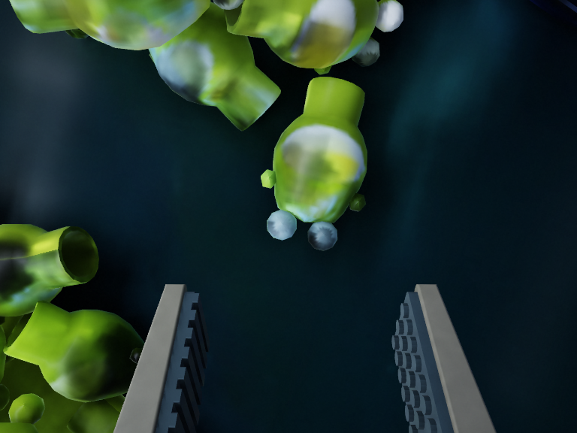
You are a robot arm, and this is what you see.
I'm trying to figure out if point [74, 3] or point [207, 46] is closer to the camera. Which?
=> point [74, 3]
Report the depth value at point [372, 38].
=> ~6.4 in
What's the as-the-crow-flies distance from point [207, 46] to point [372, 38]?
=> ~2.4 in
